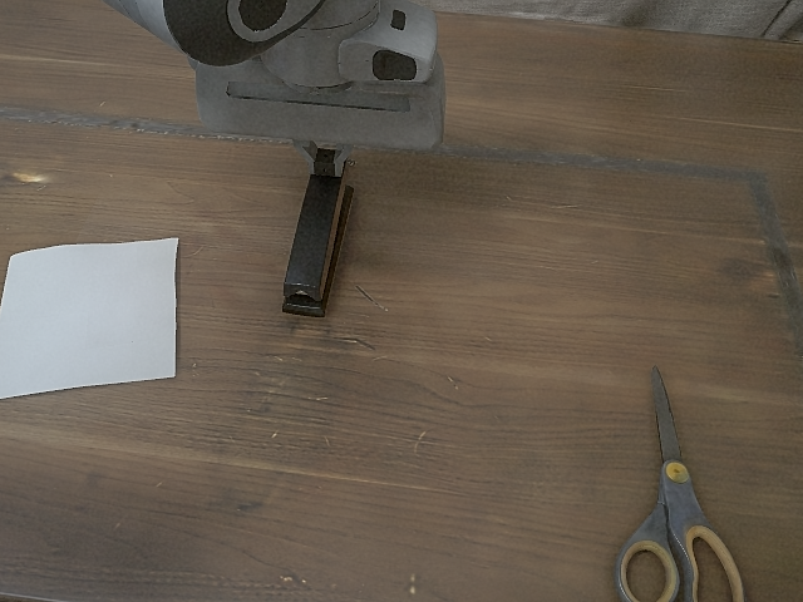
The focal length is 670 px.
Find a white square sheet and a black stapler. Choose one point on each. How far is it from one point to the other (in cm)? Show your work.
White square sheet: pixel (62, 315), depth ≈ 56.8 cm
Black stapler: pixel (308, 257), depth ≈ 55.6 cm
Difference across the image ≈ 21.6 cm
Depth difference = 56.8 - 55.6 = 1.2 cm
Distance = sqrt(difference across the image^2 + depth difference^2) = sqrt(21.6^2 + 1.2^2) = 21.6 cm
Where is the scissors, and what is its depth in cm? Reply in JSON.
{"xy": [670, 517], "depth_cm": 46.8}
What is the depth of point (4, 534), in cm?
46.3
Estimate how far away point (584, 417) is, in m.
0.53
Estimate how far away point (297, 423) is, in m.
0.52
